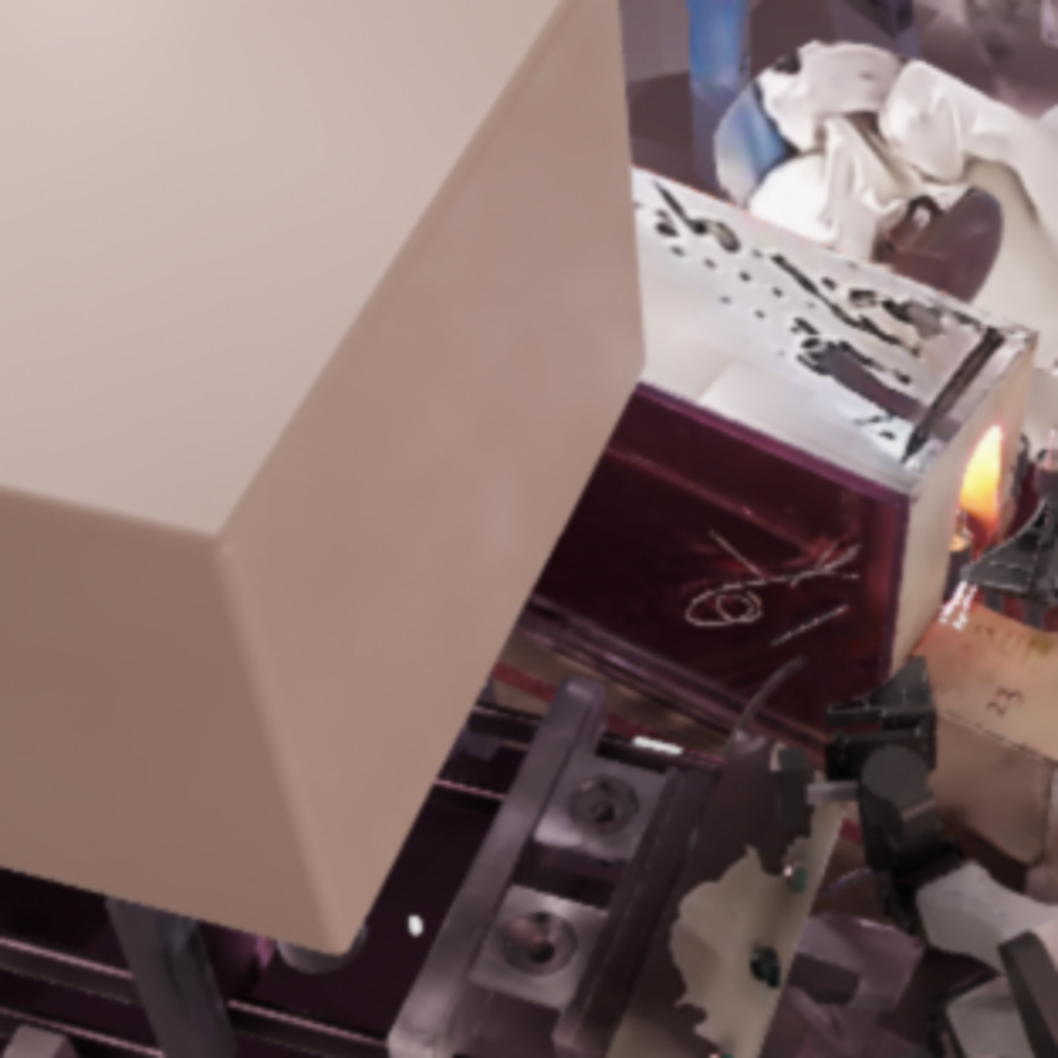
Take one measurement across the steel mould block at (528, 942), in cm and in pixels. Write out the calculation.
Actual size ≈ 9.6 cm
Endpoints: (490, 926), (584, 966)
Size in pixels = √((584 − 490)² + (966 − 926)²) = 102 px
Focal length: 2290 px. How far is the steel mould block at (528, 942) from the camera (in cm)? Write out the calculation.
Depth = focal length × actual size / size in pixels = 2290 × 9.6 / 102 = 215.5 cm
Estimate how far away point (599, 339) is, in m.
1.924
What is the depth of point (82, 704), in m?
1.500
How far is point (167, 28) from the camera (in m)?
1.661
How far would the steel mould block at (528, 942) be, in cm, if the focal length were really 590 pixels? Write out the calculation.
Depth = focal length × actual size / size in pixels = 590 × 9.6 / 102 = 55.5 cm
